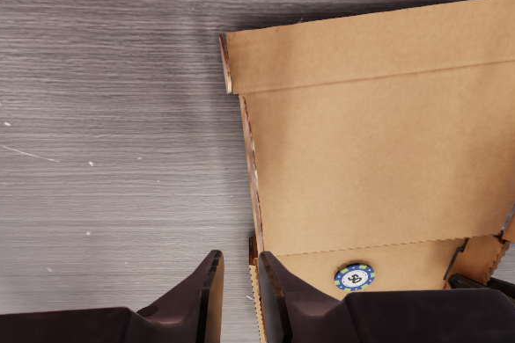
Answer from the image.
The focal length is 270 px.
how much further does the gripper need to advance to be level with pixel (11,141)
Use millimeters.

About 88 millimeters along the axis.

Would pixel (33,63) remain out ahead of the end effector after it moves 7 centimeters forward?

yes

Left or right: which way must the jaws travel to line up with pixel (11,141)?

Left, I think.

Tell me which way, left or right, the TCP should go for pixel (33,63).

Left, I think.

